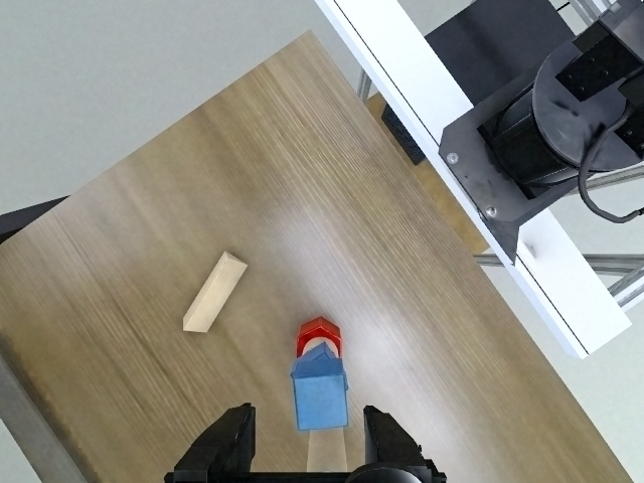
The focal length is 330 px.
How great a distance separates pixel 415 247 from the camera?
318mm

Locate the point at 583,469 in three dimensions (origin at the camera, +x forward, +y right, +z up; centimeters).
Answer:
(30.8, 24.1, -21.0)

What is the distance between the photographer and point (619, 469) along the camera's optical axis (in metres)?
0.31

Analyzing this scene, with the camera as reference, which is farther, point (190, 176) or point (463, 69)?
point (463, 69)

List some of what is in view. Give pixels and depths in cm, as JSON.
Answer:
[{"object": "blue cube", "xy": [319, 412], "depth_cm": 18.9}, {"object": "red hexagonal block", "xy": [314, 328], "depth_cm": 27.7}, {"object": "wooden triangular prism", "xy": [217, 280], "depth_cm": 29.9}]

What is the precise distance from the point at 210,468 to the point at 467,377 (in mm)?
270

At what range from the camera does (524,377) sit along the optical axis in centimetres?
31.2

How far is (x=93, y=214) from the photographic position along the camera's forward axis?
1.065 ft

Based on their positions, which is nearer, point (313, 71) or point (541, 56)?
point (313, 71)

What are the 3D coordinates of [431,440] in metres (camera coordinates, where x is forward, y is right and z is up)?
(0.311, 0.102, -0.185)

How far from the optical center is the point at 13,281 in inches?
12.73

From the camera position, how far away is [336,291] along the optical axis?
31.8 cm

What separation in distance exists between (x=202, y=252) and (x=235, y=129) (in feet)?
0.41

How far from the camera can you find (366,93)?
77.8 cm

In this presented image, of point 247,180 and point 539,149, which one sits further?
point 247,180

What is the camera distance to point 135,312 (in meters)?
0.32

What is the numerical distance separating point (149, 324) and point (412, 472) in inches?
11.39

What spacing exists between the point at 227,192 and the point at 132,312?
14.7cm
